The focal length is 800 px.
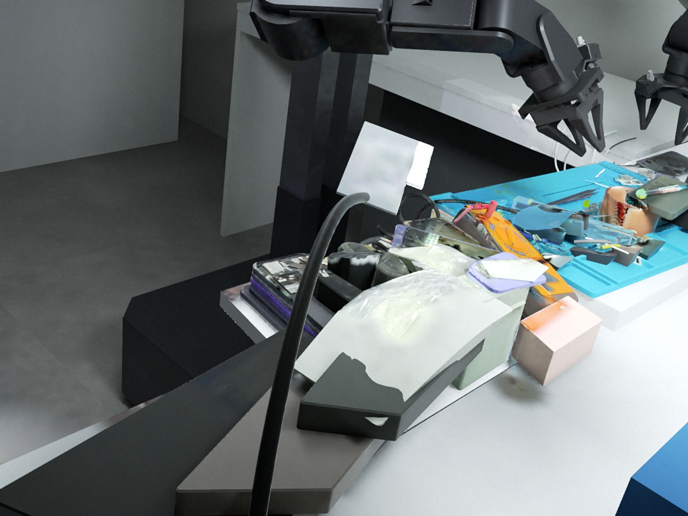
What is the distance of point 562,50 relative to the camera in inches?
39.12

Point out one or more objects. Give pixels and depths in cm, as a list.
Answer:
- blue protective film (536, 220): 109.7 cm
- dark grey box (361, 399): 65.7 cm
- white packaging sheet (413, 346): 72.1 cm

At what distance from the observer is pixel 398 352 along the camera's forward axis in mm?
712

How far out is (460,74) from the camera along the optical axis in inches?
77.62

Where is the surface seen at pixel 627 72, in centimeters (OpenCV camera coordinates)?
(77.4, -50.7, 218.3)

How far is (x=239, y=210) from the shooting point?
8.831 feet

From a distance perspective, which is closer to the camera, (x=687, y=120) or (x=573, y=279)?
(x=573, y=279)

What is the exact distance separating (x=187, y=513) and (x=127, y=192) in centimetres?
242.3

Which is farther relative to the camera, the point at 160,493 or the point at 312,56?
the point at 312,56

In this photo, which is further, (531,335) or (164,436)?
(531,335)

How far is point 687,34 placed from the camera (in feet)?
4.394

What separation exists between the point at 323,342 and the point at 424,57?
1486mm

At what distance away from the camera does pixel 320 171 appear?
1598 mm

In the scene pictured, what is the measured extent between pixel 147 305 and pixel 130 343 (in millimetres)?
98

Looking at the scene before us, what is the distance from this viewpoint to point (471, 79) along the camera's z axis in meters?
1.940

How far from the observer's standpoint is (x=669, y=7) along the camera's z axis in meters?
2.064

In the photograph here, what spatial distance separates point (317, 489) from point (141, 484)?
136mm

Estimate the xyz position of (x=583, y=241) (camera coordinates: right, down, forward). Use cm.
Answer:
(32.4, -2.3, 108.1)
